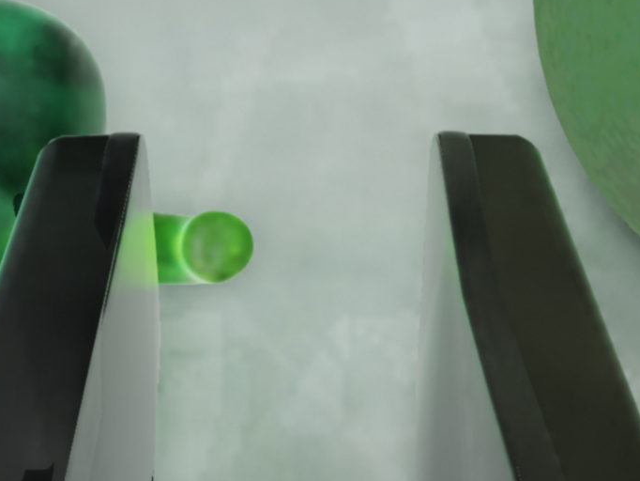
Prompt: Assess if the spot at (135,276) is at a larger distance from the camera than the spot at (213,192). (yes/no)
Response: No

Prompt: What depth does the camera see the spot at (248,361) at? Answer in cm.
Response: 13.5 cm

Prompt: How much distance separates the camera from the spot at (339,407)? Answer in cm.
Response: 13.2 cm

